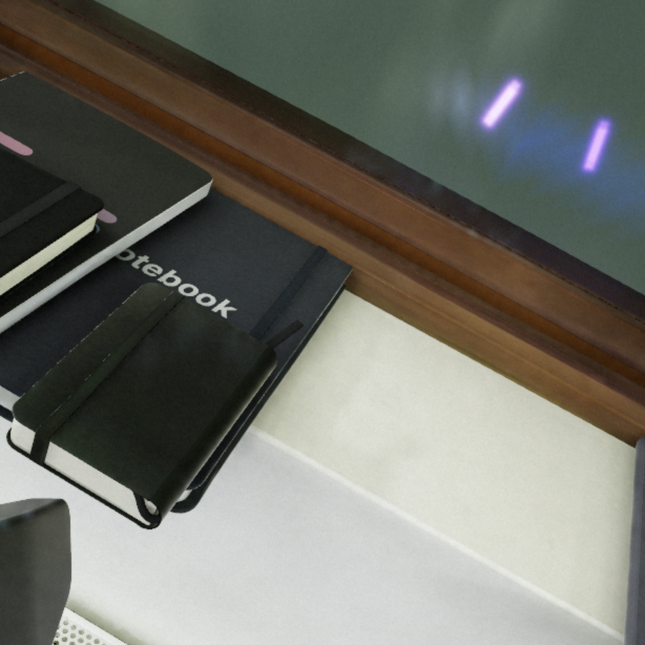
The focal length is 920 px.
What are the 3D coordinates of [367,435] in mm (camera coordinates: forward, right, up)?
(443, 21, -54)

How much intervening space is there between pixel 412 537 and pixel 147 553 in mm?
152

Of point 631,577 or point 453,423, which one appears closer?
point 631,577

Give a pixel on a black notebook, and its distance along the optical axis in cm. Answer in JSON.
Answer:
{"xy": [119, 412], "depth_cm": 34.9}

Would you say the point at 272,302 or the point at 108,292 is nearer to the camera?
the point at 108,292

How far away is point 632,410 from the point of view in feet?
1.69

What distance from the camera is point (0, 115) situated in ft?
1.59

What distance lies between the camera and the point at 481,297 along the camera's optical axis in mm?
571

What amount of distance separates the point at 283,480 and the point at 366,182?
0.688ft

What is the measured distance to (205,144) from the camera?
1.921 feet

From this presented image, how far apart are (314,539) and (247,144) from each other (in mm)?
256

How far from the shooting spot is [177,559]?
1.580ft

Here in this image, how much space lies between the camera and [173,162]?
505 mm

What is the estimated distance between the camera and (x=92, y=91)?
1.941ft

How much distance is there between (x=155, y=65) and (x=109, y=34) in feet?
0.13

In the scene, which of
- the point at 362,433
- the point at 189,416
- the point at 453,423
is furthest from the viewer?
the point at 453,423

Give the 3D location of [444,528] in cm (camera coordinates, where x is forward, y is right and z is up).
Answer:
(41.5, 5.5, -9.2)

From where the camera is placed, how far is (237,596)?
1.571ft
